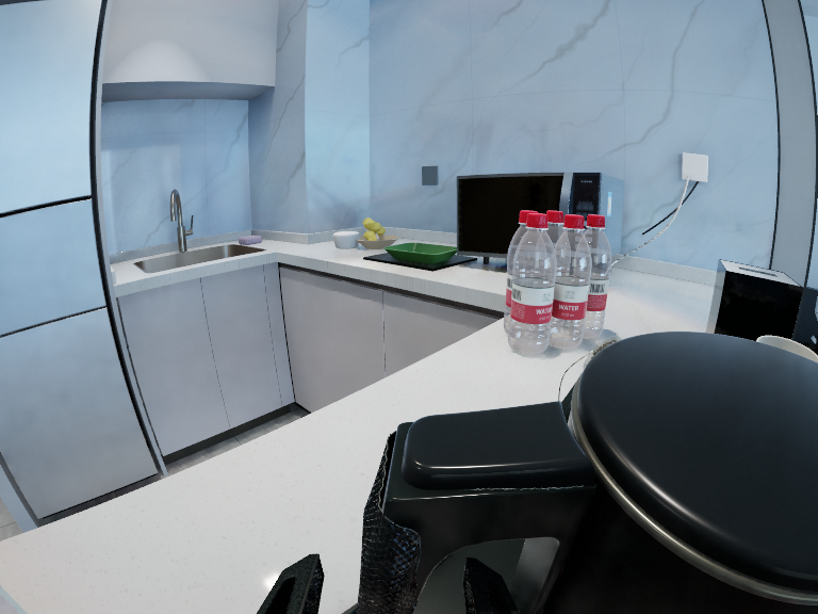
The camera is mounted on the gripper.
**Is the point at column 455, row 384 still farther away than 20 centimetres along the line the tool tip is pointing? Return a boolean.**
True

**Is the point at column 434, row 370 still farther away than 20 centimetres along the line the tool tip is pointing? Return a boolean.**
True

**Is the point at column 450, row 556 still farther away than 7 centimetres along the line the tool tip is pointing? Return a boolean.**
True

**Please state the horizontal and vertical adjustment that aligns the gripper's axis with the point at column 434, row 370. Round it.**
Right by 4 centimetres, then down by 13 centimetres.

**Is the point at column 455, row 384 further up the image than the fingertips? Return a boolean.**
True.

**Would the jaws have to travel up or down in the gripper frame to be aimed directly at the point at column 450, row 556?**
Down.

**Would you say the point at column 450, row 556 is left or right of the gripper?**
Right.

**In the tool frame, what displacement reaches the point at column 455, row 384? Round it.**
Right by 6 centimetres, then down by 13 centimetres, then forward by 37 centimetres.

